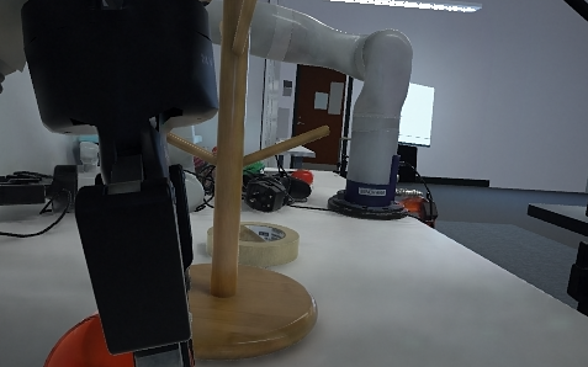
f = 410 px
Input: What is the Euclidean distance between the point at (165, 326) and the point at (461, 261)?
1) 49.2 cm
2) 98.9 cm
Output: 1)
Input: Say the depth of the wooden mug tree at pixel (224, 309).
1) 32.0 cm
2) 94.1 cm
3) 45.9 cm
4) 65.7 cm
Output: 1)
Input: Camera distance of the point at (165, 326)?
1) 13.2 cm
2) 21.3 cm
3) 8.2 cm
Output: 1)
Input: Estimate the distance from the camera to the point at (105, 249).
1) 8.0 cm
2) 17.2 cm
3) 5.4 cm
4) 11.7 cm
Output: 4)
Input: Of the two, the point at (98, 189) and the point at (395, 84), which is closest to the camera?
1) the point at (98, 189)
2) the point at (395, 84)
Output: 1)
